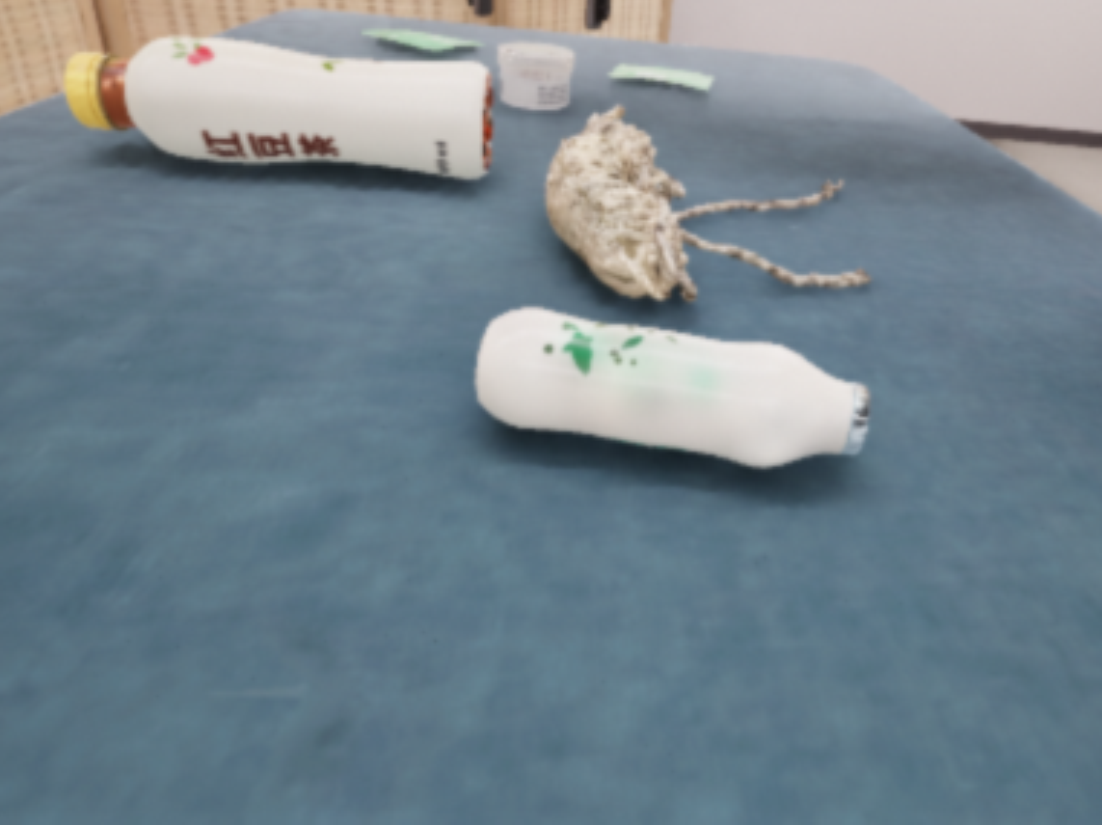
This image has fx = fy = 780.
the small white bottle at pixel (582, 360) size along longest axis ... 0.112 m
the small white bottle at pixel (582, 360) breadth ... 0.034 m
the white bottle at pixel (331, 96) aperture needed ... 0.058 m
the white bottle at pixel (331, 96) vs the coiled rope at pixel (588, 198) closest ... the coiled rope
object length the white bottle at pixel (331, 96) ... 0.205 m
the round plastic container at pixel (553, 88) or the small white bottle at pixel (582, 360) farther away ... the round plastic container
